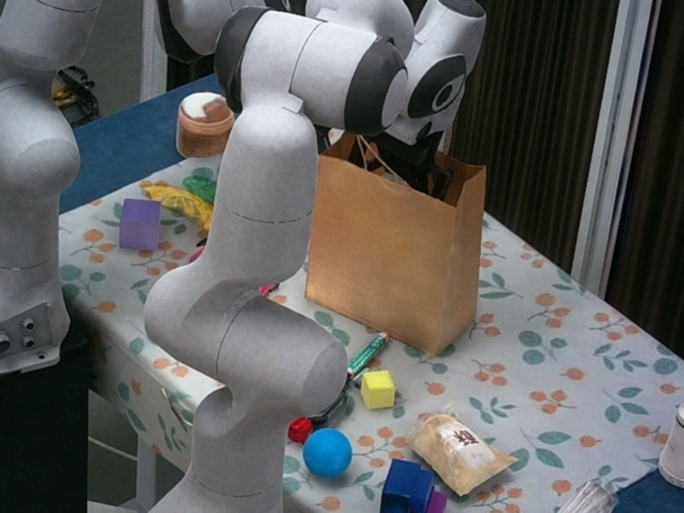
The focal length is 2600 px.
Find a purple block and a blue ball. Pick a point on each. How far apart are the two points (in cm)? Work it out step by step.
Purple block: at (135, 226), depth ≈ 361.0 cm
Blue ball: at (336, 457), depth ≈ 325.6 cm
Offset in the image plane ≈ 40.5 cm
Depth offset = 361.0 − 325.6 = 35.4 cm
Distance = √(offset in the image plane² + depth offset²) = √(40.5² + 35.4²) = 53.8 cm
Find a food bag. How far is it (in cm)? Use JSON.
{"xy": [457, 470], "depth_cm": 327.9}
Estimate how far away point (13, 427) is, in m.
3.47
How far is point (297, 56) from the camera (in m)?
2.81
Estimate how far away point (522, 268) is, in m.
3.66
